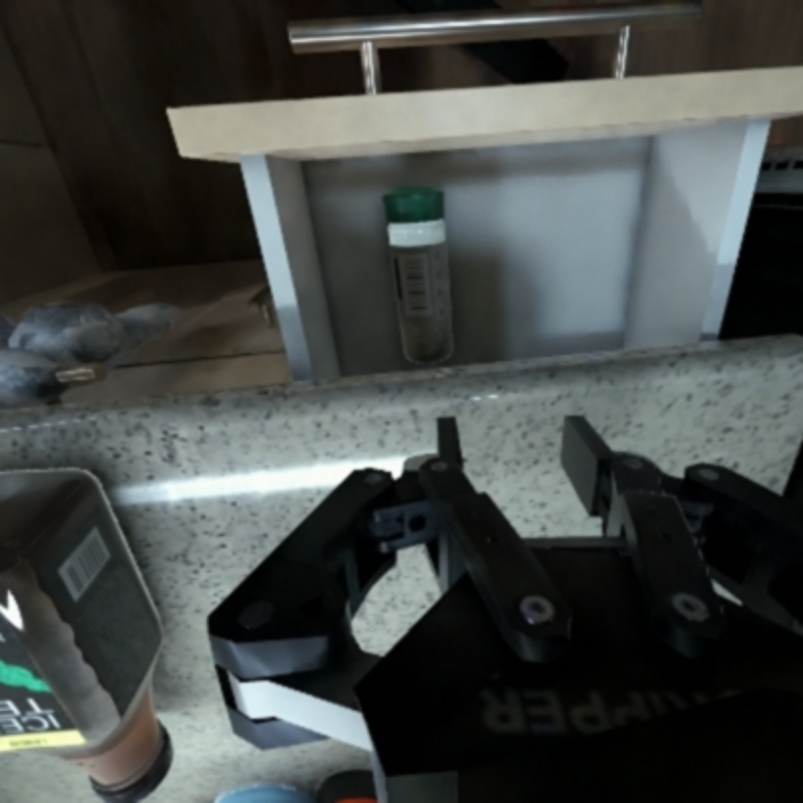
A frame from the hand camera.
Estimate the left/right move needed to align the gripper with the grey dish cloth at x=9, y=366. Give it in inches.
I'd say 11.0in to the left.
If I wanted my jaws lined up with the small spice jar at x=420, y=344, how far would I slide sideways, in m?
0.038m to the left, approximately.
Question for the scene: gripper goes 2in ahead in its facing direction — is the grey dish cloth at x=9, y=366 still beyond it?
yes
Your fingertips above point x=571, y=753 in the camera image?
Yes.
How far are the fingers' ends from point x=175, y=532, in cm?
19.1cm, roughly.
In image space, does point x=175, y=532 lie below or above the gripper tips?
In the photo, point x=175, y=532 is below the gripper tips.
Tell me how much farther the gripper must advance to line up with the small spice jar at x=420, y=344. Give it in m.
Still 0.149m.
